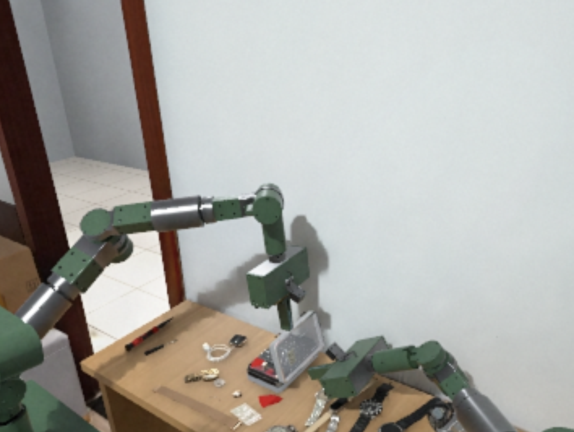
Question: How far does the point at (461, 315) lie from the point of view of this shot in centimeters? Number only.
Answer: 93.9

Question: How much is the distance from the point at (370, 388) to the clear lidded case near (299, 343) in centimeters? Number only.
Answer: 18.1

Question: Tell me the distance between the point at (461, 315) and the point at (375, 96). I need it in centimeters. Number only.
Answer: 43.3

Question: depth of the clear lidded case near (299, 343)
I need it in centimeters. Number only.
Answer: 106.9

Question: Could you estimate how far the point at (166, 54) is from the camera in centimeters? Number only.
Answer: 118.9

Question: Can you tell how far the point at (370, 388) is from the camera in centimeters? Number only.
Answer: 106.2

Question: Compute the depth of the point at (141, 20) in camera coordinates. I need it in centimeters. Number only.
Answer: 119.4

